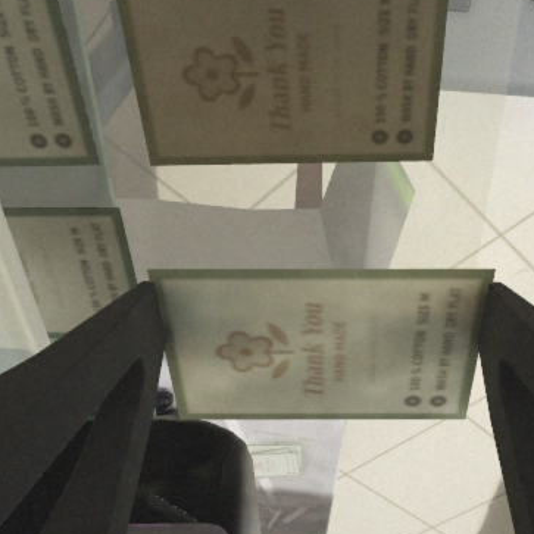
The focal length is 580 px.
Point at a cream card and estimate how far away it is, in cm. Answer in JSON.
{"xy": [228, 99], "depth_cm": 12.2}
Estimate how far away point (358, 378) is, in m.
0.124
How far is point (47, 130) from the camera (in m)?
0.129
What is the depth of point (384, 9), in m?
0.113
